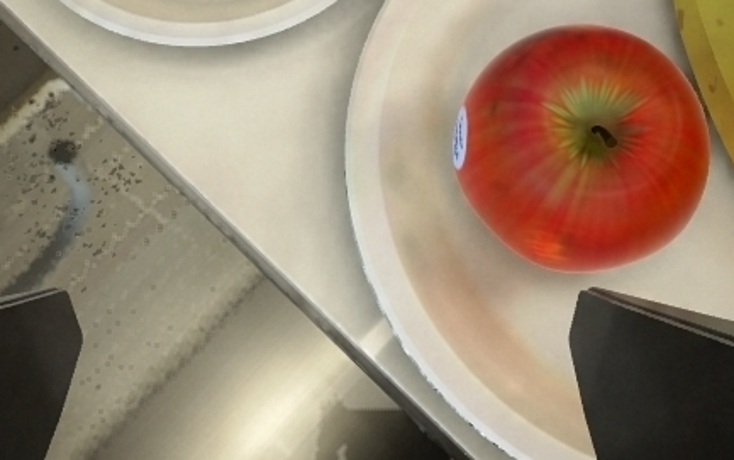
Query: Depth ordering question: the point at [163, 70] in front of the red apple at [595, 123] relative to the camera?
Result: no
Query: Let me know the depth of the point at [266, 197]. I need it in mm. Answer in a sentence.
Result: Measured from the camera, the point at [266, 197] is 300 millimetres away.
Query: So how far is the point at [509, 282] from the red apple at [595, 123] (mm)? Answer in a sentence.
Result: In the real scene, the point at [509, 282] and the red apple at [595, 123] are separated by 69 millimetres, point to point.
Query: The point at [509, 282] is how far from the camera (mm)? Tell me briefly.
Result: The camera depth at the point at [509, 282] is 287 millimetres.
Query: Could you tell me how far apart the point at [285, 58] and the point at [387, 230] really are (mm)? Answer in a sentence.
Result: The distance separating the point at [285, 58] and the point at [387, 230] is roughly 79 millimetres.
